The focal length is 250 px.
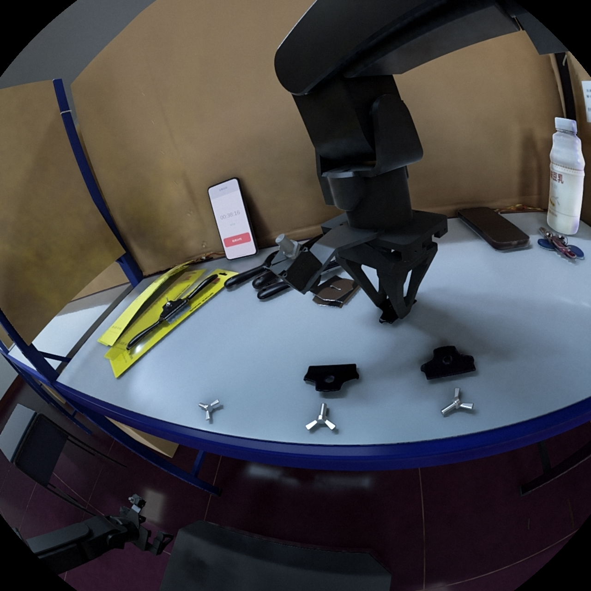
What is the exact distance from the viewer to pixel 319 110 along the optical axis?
146 millimetres

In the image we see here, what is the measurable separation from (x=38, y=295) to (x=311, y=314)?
1.818ft

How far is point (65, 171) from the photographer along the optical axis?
390 millimetres

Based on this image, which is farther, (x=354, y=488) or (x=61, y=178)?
(x=354, y=488)

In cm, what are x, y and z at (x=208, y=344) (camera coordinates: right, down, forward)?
(-11.0, 6.3, 30.6)

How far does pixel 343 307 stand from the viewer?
11.35 inches

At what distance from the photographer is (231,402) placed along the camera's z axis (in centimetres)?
22.2

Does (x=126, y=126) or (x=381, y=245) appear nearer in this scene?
(x=381, y=245)

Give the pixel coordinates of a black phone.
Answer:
(500, 231)

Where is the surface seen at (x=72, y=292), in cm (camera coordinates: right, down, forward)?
(-49.9, -0.7, 41.1)

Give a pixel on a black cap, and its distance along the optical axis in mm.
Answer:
(433,371), 178 mm

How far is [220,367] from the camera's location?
266mm

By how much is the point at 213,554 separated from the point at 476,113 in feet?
3.822

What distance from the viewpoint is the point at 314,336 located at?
26.5 centimetres

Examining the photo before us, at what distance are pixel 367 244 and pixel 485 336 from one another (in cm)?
14.4

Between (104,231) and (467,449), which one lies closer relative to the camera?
(467,449)

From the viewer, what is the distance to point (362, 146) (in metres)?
0.144

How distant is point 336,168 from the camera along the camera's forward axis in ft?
0.633

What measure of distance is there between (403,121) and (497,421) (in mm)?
224
